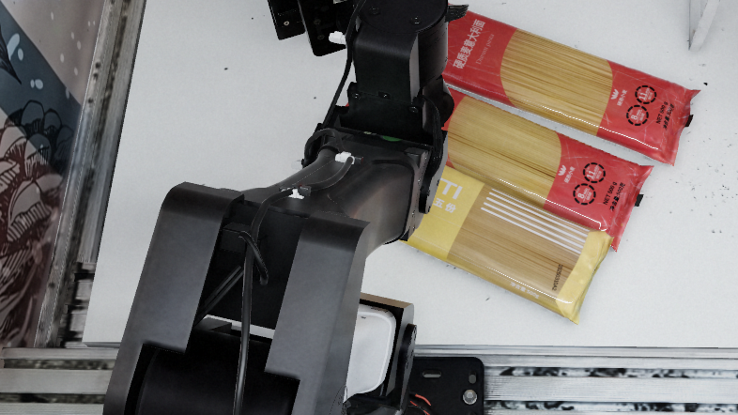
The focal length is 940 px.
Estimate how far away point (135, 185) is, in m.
0.879
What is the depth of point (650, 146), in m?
0.880
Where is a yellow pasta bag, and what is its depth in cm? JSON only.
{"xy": [486, 240], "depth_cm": 83.3}
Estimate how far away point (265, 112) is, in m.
0.914
